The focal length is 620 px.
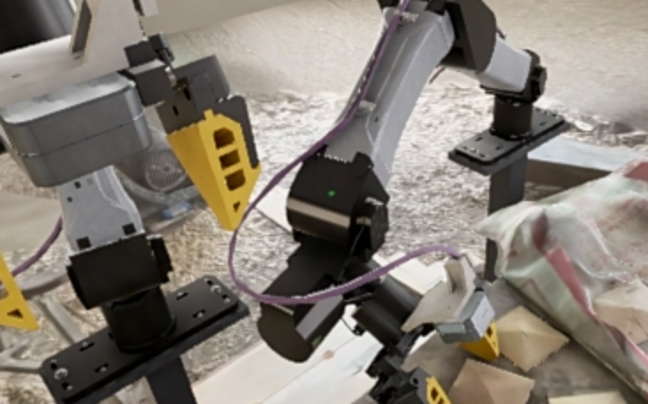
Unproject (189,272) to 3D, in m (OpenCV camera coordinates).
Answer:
(-0.440, 0.239, 2.094)

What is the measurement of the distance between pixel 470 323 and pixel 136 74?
36.5 cm

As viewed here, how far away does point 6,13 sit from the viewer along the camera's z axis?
260 mm

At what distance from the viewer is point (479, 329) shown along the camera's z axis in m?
0.50

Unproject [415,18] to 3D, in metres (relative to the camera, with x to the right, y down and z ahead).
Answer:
(0.086, -0.168, 0.569)

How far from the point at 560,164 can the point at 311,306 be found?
1.75m

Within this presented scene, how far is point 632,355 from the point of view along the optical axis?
0.56 meters

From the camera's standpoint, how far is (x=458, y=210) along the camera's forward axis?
2200 mm

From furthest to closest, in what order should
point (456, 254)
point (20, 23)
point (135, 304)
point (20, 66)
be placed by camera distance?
point (135, 304)
point (456, 254)
point (20, 23)
point (20, 66)

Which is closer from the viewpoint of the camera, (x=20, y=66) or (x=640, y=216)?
(x=20, y=66)

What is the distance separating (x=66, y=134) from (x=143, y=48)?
0.131ft

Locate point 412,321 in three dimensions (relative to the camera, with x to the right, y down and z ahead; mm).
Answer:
(79, 106, 535)

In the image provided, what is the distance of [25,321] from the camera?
10.89 inches

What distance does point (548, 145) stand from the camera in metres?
2.17

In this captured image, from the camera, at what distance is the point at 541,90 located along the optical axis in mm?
875

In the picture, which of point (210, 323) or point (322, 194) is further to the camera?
point (210, 323)

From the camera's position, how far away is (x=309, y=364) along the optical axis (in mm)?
1580

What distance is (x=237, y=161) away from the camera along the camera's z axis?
0.32 metres

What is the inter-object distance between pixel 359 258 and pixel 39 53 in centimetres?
35.4

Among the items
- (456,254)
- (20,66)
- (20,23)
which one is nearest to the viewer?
(20,66)

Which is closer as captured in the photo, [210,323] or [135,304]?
[135,304]

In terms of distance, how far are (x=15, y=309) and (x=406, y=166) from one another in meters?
2.28

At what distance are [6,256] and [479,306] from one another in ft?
4.27
